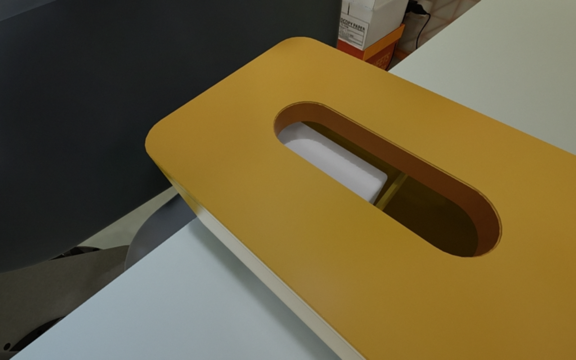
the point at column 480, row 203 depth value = 11.6 cm
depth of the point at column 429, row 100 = 14.6 cm
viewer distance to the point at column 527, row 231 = 10.4 cm
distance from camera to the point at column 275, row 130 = 14.6 cm
